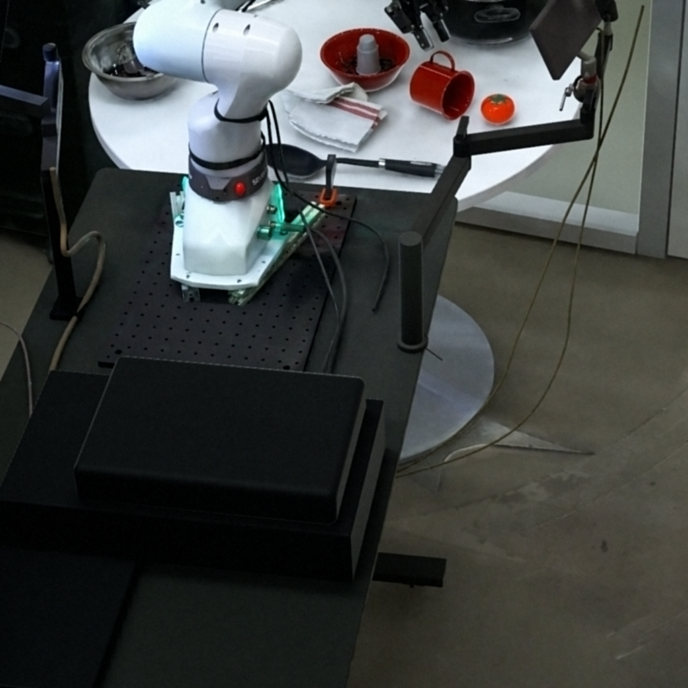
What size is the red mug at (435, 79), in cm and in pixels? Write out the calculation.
Actual size ≈ 11.6 cm
Edges: (415, 69), (472, 99)
Size in the image = √((472 - 415)² + (99 - 69)²) = 64 px
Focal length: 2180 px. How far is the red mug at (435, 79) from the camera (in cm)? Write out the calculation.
Distance = focal length · actual size / size in the image = 2180 · 11.6 / 64 = 395.1 cm
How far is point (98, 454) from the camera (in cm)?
285.1
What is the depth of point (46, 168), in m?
3.129
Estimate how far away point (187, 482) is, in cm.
281.1
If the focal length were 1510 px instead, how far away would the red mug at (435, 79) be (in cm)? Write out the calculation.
Distance = focal length · actual size / size in the image = 1510 · 11.6 / 64 = 273.7 cm
